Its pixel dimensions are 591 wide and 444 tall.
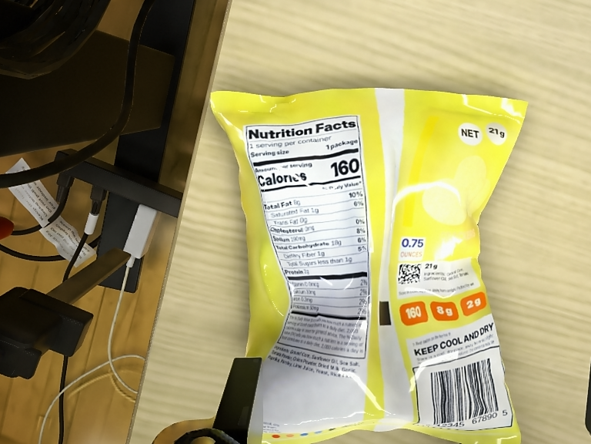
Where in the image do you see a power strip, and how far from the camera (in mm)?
[164, 198], 850 mm

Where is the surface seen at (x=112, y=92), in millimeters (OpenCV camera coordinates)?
(-186, -131, 617)

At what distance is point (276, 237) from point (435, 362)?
80 millimetres

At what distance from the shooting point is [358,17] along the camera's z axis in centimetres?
25.3

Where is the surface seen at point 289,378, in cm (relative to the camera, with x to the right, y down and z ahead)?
(-0.2, 6.0, 22.9)

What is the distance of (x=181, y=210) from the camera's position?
27.1cm

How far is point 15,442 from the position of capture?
1.09 metres

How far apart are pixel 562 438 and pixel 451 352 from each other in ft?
0.35

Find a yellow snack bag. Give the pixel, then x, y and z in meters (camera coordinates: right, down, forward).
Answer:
(381,338), at (0.033, 0.044, 0.226)

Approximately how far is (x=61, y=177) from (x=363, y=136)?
0.72 metres

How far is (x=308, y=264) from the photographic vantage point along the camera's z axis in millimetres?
235

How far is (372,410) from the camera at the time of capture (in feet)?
0.73

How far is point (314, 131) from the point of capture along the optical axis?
237mm

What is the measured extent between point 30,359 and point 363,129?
0.18 meters

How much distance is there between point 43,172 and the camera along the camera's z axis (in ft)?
0.80

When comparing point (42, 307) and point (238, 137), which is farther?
point (42, 307)

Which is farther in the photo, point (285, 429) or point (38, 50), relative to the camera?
point (38, 50)

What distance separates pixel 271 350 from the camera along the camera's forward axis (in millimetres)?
244

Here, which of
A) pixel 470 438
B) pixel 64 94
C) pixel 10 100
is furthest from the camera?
pixel 64 94
